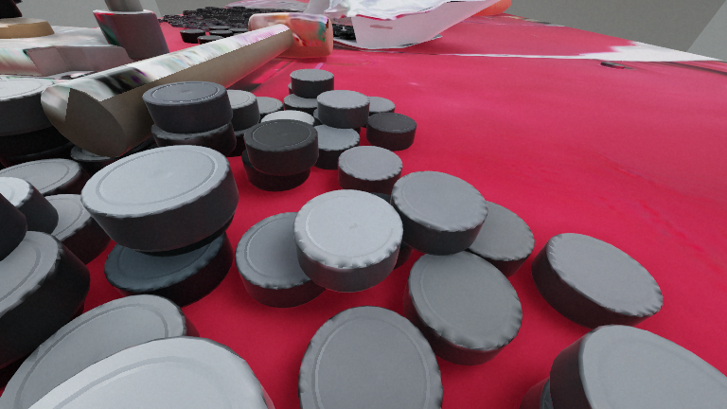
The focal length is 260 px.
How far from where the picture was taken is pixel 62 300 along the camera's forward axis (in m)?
0.07

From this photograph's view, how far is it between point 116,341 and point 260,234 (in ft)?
0.15

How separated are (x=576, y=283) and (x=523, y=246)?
19mm

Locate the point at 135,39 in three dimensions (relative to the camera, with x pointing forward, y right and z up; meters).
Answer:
(0.229, -0.203, 0.147)

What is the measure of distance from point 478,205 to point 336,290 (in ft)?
0.19

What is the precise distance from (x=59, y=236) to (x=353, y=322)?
0.10m

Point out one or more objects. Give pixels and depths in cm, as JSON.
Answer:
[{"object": "mallet", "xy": [76, 110], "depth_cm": 11.0}, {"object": "round grey cap", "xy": [357, 236], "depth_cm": 7.7}]

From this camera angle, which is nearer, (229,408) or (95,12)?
(229,408)

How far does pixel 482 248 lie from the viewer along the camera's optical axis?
0.310ft

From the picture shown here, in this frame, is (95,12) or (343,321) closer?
(343,321)

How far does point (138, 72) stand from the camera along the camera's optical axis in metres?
0.13

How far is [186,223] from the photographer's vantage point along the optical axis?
0.218 feet

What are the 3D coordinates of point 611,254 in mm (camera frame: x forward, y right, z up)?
(96, 93, -19)

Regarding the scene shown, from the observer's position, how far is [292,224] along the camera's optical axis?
0.10 meters

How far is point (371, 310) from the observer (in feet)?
0.24

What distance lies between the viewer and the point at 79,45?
223 mm

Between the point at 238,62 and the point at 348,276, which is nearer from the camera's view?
the point at 348,276

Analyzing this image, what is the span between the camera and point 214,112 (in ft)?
0.39
